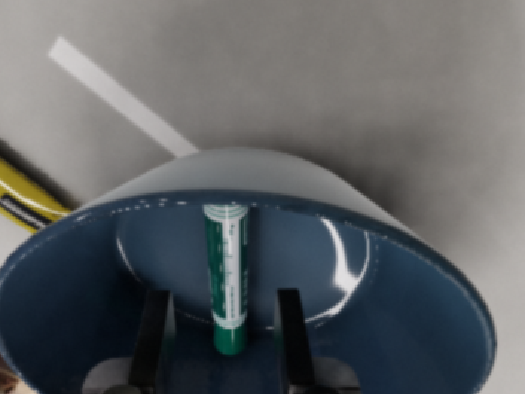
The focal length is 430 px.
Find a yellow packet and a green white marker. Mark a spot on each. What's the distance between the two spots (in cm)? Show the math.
Yellow packet: at (37, 210), depth: about 18.9 cm
Green white marker: at (228, 307), depth: about 20.0 cm
Difference in the image plane: about 9.4 cm
Depth difference = 20.0 - 18.9 = 1.1 cm
Total distance = sqrt(difference in the image plane^2 + depth difference^2) = sqrt(9.4^2 + 1.1^2) = 9.5 cm
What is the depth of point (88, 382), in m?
0.113
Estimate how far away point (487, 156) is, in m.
0.163
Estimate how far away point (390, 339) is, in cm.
19.9
